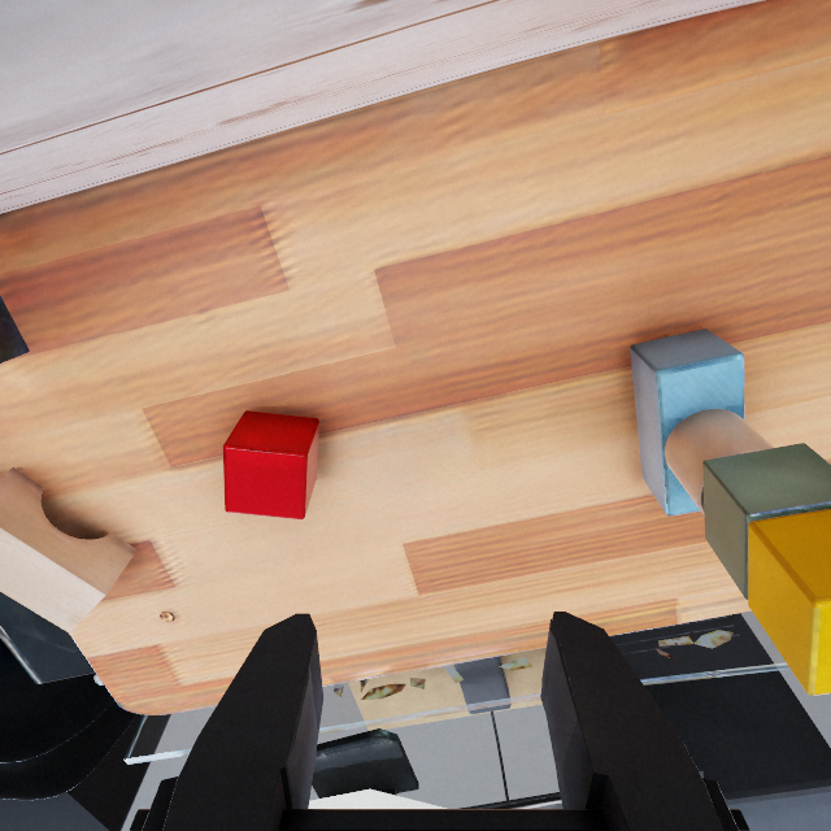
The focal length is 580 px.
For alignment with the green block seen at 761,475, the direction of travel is right.
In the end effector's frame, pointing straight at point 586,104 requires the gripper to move up.
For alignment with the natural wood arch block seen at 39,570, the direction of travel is left.
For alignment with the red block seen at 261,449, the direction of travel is left.
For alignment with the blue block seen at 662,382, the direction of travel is right.
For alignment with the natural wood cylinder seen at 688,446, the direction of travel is right.
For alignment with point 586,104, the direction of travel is right.
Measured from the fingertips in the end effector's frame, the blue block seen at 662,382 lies 3.1 inches to the right, 1.2 inches up and 3.3 inches forward.
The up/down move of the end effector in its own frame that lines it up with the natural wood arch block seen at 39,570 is 2.0 inches down.
